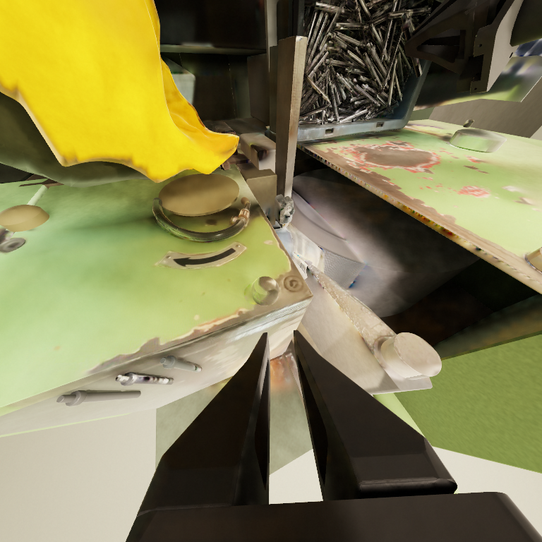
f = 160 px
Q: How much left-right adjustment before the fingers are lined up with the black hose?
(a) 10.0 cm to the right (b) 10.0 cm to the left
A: b
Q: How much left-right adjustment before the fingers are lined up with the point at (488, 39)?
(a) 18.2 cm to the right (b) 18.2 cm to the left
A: a
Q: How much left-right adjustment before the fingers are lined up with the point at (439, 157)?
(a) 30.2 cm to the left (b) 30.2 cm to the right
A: b
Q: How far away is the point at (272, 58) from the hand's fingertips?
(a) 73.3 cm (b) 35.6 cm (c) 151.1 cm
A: b
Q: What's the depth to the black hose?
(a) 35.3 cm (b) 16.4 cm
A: b
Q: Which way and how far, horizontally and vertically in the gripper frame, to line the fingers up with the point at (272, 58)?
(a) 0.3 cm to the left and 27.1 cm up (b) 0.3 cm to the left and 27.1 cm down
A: a
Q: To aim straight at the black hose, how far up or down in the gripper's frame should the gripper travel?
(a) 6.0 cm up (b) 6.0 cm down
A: a
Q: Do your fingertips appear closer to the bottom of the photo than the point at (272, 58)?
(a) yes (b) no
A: a
